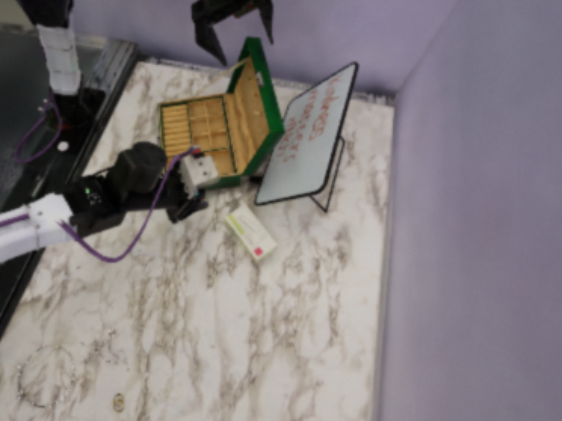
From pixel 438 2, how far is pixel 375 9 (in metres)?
0.109

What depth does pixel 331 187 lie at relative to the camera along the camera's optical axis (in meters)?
0.781

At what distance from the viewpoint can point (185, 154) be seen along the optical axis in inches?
16.68

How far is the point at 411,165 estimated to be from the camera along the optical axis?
73.1cm

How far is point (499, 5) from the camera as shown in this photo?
52.8cm

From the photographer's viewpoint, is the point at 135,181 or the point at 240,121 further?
the point at 240,121

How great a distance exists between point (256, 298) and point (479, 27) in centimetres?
59.8

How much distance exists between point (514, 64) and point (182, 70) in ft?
2.314

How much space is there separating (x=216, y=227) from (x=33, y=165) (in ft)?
1.621

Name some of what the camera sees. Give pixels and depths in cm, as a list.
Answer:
- green jewelry box (251,119): 67.9 cm
- whiteboard (298,168): 65.0 cm

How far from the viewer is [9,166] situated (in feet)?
2.230

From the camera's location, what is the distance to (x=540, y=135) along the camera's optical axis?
413mm

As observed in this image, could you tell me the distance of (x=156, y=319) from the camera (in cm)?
64.0

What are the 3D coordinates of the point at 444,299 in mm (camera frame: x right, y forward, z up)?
(208, 531, -115)

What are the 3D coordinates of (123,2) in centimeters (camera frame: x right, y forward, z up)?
(-41.5, 72.5, 54.9)

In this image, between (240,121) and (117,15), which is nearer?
(240,121)

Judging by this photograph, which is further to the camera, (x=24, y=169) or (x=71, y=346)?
(x=24, y=169)

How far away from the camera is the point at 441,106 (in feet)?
2.128
